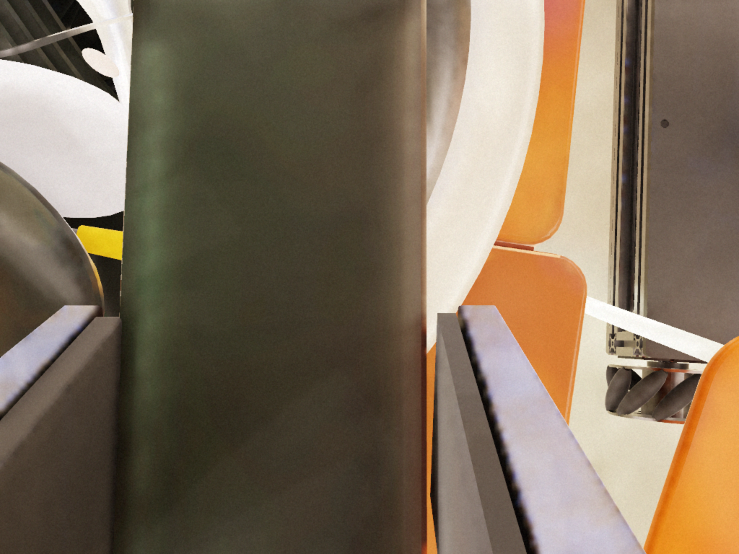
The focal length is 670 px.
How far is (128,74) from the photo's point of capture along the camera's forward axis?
0.589ft

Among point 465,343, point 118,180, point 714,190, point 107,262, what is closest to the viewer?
point 465,343

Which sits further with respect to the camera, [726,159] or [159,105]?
[726,159]

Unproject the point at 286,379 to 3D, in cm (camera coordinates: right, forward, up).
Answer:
(-0.9, 7.1, -1.1)

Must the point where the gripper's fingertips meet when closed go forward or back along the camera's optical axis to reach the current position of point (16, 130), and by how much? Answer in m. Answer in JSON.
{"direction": "forward", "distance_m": 0.098}

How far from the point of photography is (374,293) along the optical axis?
72 millimetres

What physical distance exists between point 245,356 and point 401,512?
0.02m

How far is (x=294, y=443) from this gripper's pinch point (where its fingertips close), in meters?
0.008

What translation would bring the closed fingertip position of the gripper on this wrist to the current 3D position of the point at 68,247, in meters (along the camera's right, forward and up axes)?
(-0.063, 0.086, 0.022)

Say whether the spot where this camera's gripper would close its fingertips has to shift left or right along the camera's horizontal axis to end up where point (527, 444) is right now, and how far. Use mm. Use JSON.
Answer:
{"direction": "right", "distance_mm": 22}

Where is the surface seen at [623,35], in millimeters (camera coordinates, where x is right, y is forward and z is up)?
(340, 901, 322)

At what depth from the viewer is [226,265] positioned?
0.238ft

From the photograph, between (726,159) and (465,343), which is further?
(726,159)

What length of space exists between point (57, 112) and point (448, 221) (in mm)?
99

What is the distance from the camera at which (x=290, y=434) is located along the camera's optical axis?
0.07 metres

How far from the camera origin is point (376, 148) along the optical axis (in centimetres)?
7.4

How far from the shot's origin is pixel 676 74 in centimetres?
79.3

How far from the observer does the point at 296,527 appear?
0.229 feet

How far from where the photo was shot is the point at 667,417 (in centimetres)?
86.1

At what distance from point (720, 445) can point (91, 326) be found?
607 mm

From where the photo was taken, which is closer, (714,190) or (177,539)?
(177,539)

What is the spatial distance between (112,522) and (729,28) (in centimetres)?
91.4

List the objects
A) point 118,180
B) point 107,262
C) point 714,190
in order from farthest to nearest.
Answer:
point 714,190
point 107,262
point 118,180

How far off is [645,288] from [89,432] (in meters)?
0.79

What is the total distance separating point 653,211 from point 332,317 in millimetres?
784

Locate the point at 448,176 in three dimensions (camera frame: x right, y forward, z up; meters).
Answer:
(0.018, 0.155, 0.023)

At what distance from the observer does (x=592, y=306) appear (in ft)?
2.70
